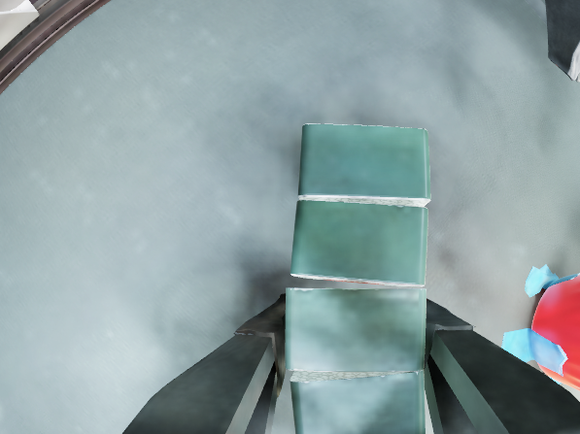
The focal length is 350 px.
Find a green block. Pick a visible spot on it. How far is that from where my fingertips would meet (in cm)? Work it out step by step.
Where the fingertips would meet: at (351, 300), depth ≈ 12.1 cm
Green block: at (327, 317), depth ≈ 8.7 cm
Forward = object depth - fingertip depth = 8.7 - 12.1 = -3.4 cm
Right of the fingertips ≈ -0.8 cm
Down from the fingertips ≈ -0.1 cm
Distance = sqrt(forward^2 + right^2 + down^2) = sqrt((-3.4)^2 + (-0.8)^2 + (-0.1)^2) = 3.5 cm
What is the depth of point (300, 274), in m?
0.09
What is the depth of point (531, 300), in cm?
19.6
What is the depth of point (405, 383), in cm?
8.5
